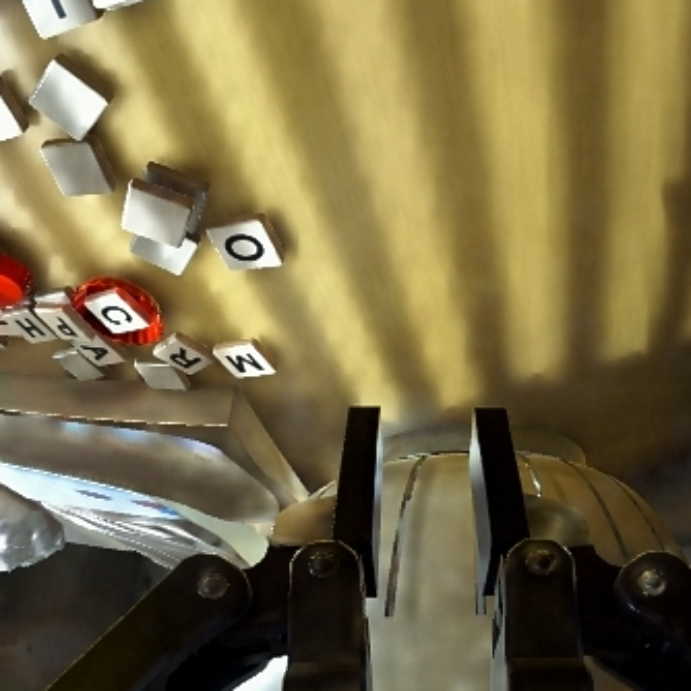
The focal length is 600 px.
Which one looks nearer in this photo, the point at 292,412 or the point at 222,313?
the point at 222,313

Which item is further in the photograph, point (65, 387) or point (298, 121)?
point (65, 387)

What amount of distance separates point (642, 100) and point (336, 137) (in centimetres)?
7.5

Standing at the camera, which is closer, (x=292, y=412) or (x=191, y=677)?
(x=191, y=677)

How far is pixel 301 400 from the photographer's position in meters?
0.252

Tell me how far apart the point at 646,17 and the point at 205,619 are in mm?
143

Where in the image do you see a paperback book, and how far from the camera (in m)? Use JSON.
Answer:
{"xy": [185, 433], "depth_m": 0.246}

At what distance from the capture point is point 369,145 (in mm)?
141

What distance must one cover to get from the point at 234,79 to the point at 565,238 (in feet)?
0.329

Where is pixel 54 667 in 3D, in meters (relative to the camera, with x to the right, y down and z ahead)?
(-0.451, 0.512, 0.782)

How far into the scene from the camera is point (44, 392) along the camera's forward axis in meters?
0.260

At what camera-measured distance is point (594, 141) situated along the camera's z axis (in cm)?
13.3

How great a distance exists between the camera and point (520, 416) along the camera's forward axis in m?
0.251

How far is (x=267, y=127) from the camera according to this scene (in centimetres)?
14.0

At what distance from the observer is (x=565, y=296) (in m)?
0.183

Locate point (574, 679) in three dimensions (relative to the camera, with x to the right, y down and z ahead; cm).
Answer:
(3.0, 4.9, 7.2)

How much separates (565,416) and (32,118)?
0.754 feet

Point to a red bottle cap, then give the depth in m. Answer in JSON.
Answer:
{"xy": [137, 290], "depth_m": 0.193}

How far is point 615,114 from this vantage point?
12.5cm
